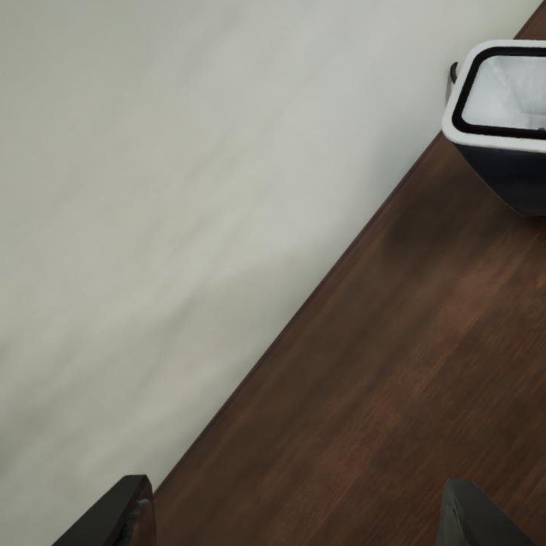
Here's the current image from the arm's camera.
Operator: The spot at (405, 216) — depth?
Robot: 58.7 centimetres.
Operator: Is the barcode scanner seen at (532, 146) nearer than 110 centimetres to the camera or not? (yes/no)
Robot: yes
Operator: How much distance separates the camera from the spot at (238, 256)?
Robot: I'd estimate 56.0 centimetres.
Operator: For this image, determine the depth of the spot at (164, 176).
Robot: Looks like 51.1 centimetres.
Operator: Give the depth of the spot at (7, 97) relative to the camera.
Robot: The depth is 44.7 centimetres.
